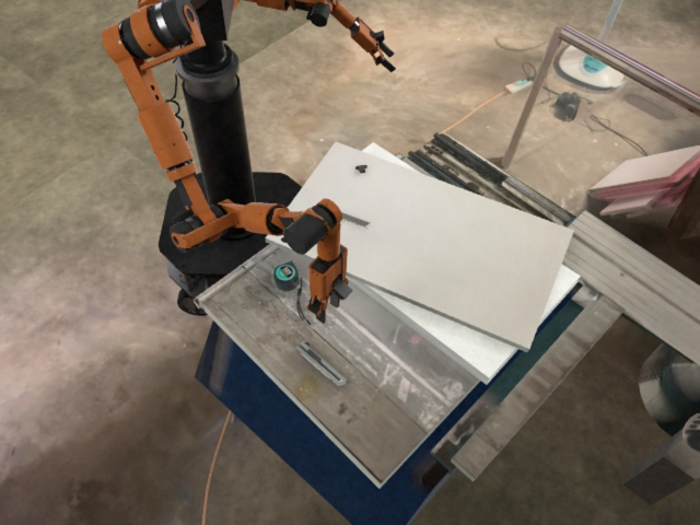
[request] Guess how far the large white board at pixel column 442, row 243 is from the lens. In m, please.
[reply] I'd say 1.56 m.
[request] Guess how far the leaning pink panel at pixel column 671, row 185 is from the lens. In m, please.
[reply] I'd say 2.46 m.
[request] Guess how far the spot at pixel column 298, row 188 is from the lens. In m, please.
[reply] I'd say 2.21 m.
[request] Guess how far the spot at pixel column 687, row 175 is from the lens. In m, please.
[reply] I'd say 2.46 m.
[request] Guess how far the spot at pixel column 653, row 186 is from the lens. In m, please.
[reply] I'd say 2.53 m.
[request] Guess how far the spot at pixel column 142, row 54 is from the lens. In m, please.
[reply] I'd say 1.10 m.
